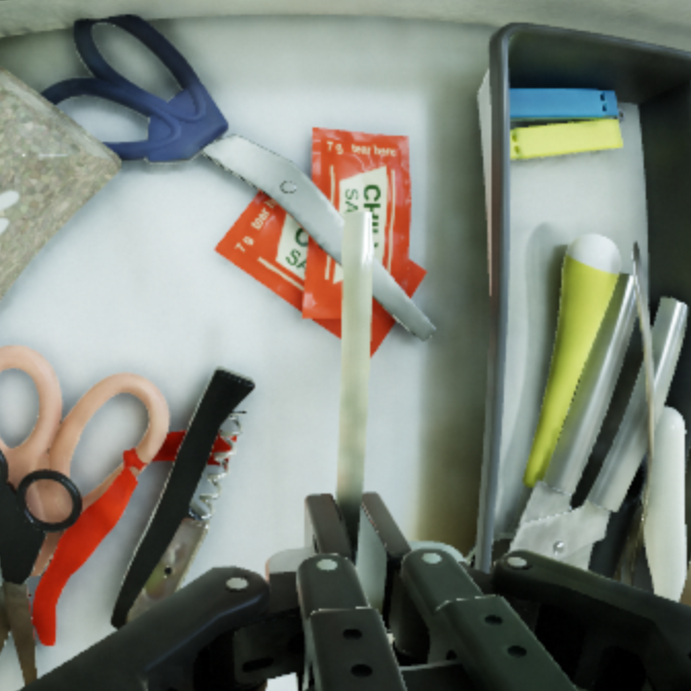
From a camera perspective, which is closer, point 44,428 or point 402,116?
point 44,428

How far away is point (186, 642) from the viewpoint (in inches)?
3.63

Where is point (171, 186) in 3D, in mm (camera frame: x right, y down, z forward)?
(-68, -65, 241)

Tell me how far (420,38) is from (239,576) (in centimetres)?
23.2

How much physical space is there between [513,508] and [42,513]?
210mm

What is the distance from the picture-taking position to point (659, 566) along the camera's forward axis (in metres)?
0.29

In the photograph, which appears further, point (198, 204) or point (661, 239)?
point (661, 239)

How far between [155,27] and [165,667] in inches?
9.37

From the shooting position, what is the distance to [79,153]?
19.9 cm

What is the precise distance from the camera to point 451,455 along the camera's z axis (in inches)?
10.99

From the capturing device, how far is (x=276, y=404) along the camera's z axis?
261 millimetres

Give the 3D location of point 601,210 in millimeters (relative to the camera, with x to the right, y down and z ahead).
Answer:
(118, -61, 271)

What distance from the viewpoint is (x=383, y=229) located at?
25.2cm

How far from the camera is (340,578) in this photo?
0.12m

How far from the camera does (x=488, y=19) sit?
0.25 m

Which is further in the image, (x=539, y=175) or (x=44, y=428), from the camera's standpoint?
(x=539, y=175)

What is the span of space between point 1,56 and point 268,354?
0.566 ft
